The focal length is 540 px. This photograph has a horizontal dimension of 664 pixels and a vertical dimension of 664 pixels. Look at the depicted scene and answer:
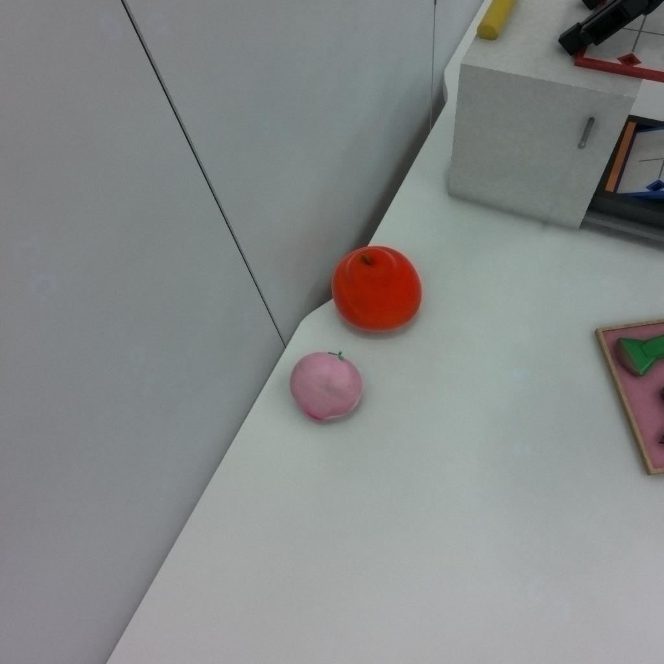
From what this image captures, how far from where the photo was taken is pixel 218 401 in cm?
47.8

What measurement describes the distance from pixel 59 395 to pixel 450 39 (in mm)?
662

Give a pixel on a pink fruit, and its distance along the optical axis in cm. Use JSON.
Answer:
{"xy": [323, 396], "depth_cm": 47.8}

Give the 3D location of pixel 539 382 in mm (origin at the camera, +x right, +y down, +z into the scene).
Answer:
(197, 48, 513)

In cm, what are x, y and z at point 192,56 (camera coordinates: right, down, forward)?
(-8.0, -15.7, 30.8)

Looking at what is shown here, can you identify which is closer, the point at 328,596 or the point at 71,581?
the point at 71,581

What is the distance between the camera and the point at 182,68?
305 mm

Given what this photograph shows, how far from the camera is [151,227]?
0.33 meters

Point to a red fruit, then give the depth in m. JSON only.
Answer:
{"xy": [375, 275], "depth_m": 0.494}

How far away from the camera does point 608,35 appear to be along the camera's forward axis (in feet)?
1.39

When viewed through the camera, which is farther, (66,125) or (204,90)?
(204,90)

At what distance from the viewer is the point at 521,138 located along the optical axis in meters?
0.51

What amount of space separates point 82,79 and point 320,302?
0.40 metres

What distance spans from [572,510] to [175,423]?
1.109 ft

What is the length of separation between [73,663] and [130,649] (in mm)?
53

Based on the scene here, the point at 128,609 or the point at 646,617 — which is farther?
the point at 128,609

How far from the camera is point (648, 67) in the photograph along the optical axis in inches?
17.22

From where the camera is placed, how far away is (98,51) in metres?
0.25

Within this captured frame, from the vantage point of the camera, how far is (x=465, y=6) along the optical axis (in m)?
0.72

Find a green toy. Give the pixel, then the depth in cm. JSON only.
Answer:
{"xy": [633, 360], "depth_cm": 49.6}
